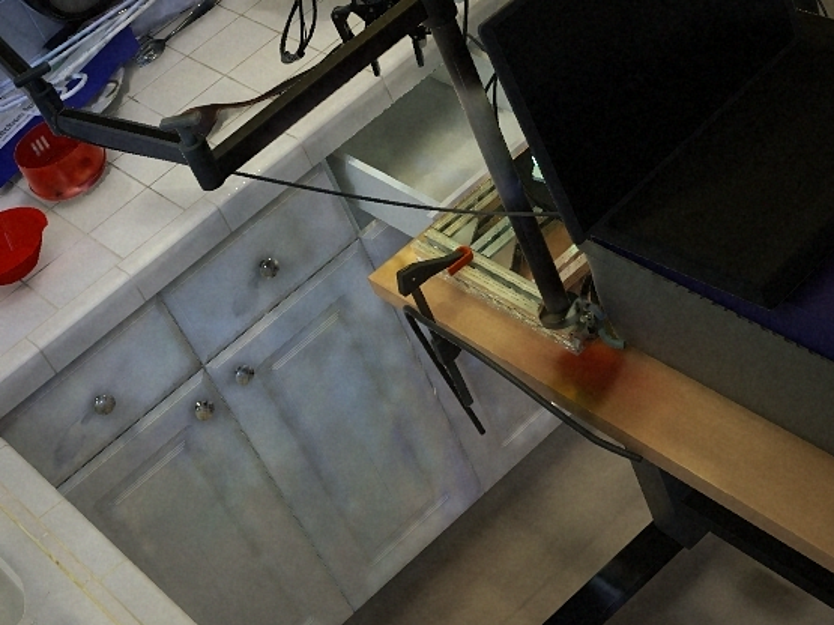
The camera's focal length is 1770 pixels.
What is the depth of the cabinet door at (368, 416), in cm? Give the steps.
Actual size ≈ 30.8 cm
Endpoints: (270, 476), (428, 380)
Size in the image = √((428 − 270)² + (476 − 380)²) = 185 px
Distance = focal length × actual size / size in the image = 1770 × 30.8 / 185 = 294.7 cm
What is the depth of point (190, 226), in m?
2.436
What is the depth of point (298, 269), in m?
2.597
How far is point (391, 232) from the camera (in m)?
2.685
